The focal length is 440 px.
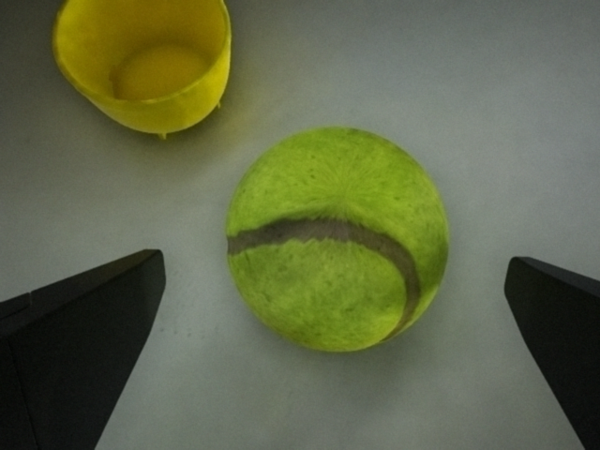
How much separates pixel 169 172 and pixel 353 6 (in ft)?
0.361

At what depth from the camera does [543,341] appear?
0.309 ft

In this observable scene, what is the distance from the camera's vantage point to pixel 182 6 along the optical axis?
16.9cm

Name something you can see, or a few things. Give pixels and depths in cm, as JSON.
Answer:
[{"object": "tennis ball", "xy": [338, 216], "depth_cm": 9.7}]

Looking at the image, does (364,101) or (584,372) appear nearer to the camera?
(584,372)

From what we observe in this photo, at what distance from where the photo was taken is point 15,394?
62mm

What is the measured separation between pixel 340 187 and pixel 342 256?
16 mm

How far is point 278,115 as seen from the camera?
17.8 cm

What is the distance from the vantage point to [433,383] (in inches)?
5.72

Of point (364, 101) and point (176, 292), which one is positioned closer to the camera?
point (176, 292)

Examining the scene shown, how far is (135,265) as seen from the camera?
94 mm

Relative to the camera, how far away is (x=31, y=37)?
0.627ft

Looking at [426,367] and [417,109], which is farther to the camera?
[417,109]

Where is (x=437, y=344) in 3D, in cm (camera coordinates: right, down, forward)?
(4.7, 4.1, 14.9)

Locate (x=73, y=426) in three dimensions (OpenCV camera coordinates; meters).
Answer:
(-0.039, 0.035, 0.076)

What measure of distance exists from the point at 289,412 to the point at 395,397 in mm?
35

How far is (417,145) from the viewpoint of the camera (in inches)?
6.81
